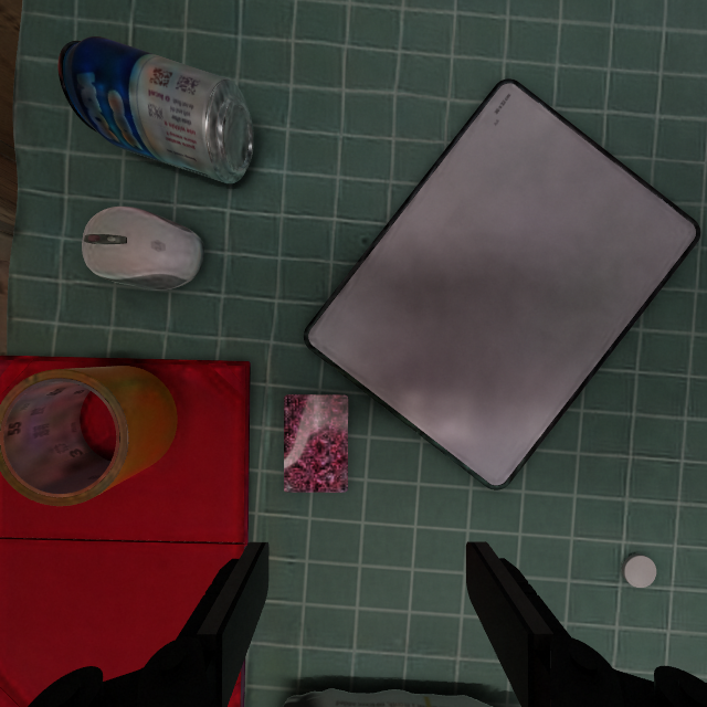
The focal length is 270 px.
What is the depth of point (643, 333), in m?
0.244
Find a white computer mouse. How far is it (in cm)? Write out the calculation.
Position in the image: (161, 243)
Edges: (133, 286), (151, 212)
Size in the image = sqrt((151 - 133)^2 + (286 - 212)^2) = 76 px
Physical size: about 6.2 cm
Distance = focal length * physical size / size in the image = 270 * 6.2 / 76 = 22.0 cm
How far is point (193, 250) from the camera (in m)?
0.226
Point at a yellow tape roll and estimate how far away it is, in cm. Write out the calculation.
Position in the image: (148, 413)
Edges: (84, 368), (91, 498)
Size in the image = sqrt((91 - 84)^2 + (498 - 368)^2) = 130 px
Physical size: about 9.0 cm
Distance = focal length * physical size / size in the image = 270 * 9.0 / 130 = 18.7 cm
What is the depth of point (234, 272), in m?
0.242
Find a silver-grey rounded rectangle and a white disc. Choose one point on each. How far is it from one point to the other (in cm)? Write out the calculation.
Silver-grey rounded rectangle: pixel (549, 267), depth: about 23.9 cm
White disc: pixel (641, 569), depth: about 24.0 cm
Difference in the image plane: about 28.2 cm
Depth difference = 24.0 - 23.9 = 0.1 cm
Total distance = sqrt(difference in the image plane^2 + depth difference^2) = sqrt(28.2^2 + 0.1^2) = 28.2 cm
